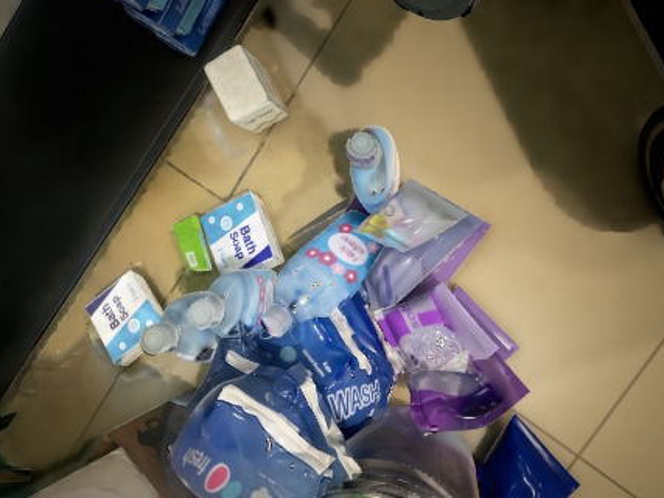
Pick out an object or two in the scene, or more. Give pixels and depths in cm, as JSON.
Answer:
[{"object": "white block", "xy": [246, 108], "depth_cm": 53.7}, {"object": "dark blue bag", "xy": [230, 422], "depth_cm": 38.2}, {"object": "purple bag", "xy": [450, 396], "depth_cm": 45.7}]

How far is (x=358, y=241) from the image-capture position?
1.775ft

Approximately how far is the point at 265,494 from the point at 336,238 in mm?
276

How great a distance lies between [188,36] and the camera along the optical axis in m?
0.545

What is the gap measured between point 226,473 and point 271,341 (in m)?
0.137

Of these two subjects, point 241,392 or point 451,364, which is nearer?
point 241,392

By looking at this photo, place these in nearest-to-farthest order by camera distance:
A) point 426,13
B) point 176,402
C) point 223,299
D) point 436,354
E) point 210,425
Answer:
1. point 426,13
2. point 210,425
3. point 223,299
4. point 436,354
5. point 176,402

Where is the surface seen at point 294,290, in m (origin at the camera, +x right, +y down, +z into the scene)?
(-0.040, 0.044, 0.476)

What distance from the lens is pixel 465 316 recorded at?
487 mm

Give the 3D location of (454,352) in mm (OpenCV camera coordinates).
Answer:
(128, 108, 466)

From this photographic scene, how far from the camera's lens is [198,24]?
0.546m

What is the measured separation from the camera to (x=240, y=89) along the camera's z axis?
53.9cm

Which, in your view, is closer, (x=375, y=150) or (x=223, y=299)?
(x=375, y=150)

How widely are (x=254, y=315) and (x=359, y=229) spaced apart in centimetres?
15.5

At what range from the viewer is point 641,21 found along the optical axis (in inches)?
11.83

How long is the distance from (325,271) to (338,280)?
0.058 ft

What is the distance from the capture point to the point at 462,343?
47.0 cm

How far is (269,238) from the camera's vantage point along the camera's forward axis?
1.888 ft
